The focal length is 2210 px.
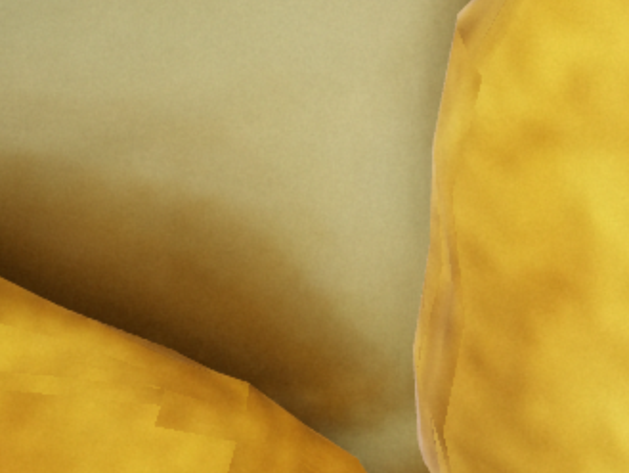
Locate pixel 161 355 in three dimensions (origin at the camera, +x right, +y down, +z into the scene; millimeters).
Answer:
(-15, 12, 224)

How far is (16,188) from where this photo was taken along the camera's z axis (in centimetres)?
23.2

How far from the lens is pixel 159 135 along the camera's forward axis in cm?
22.6

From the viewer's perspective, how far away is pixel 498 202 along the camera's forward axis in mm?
187

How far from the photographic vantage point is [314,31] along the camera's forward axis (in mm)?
217

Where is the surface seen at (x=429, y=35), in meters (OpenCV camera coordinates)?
(0.011, -0.020, 0.216)

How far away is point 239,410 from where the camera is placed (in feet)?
0.730

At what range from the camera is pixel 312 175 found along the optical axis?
226mm

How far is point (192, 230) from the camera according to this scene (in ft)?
0.762

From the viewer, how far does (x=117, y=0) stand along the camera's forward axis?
0.717 feet

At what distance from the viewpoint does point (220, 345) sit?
0.240 metres
